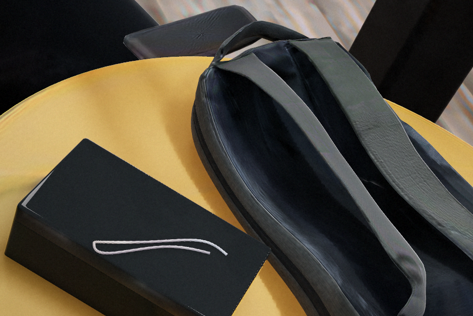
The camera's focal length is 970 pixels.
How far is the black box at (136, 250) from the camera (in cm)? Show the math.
Actual span ≈ 24.5 cm
Edges: (33, 188), (236, 310)
Span in pixels = √((236 − 33)² + (310 − 188)²) = 237 px
Distance from the camera = focal length × actual span / span in pixels = 970 × 24.5 / 237 = 100.3 cm
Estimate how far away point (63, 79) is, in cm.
160.4
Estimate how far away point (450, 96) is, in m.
1.759
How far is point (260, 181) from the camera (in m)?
1.176
